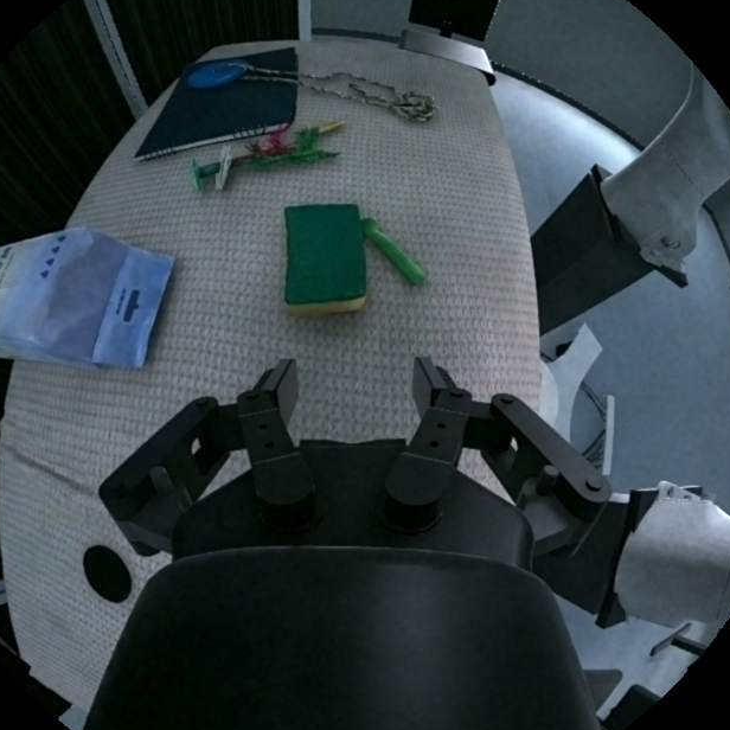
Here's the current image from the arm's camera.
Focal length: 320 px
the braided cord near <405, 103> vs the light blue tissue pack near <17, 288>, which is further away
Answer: The braided cord is further away.
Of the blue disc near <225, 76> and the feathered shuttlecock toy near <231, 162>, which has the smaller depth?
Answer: The feathered shuttlecock toy, it seems.
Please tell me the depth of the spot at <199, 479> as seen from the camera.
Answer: That's 9.2 cm.
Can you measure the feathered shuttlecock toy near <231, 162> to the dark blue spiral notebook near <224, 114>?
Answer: About 13.8 cm, straight-line.
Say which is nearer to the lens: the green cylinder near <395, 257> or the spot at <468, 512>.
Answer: The spot at <468, 512>.
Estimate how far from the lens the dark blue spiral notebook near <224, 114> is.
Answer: I'd estimate 30.0 cm.
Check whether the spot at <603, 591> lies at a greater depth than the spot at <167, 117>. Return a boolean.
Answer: False
